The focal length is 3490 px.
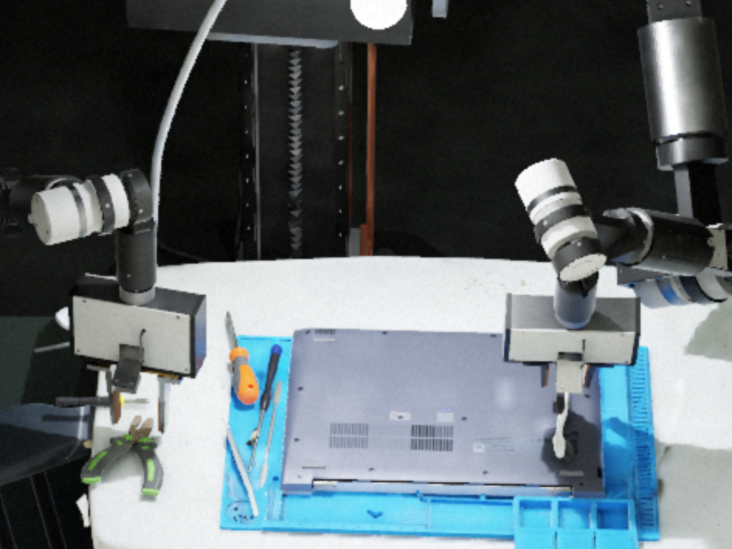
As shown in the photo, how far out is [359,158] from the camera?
535.4cm

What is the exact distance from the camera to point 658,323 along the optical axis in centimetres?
398.8

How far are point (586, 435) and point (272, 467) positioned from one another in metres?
0.34

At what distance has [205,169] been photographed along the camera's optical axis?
17.490ft

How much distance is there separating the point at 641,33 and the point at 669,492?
1.677 feet

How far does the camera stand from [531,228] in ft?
17.16

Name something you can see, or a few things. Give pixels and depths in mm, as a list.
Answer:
- blue silicone repair mat [563, 517]: 3746 mm
- grey laptop [352, 486]: 3765 mm

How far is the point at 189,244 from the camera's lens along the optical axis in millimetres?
4712

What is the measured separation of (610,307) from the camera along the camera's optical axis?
12.049 feet

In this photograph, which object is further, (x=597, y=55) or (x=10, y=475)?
(x=597, y=55)

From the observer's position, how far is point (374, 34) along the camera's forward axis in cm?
400.4

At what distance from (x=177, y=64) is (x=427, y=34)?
1.329 feet

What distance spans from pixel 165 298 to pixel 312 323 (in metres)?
0.30

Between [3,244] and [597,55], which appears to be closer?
[3,244]

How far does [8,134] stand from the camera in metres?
5.39

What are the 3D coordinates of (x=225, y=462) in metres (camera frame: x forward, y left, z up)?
(3.801, 0.153, -0.205)

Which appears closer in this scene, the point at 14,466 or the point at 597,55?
the point at 14,466

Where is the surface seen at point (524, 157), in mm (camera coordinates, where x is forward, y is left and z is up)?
(5360, -244, 180)
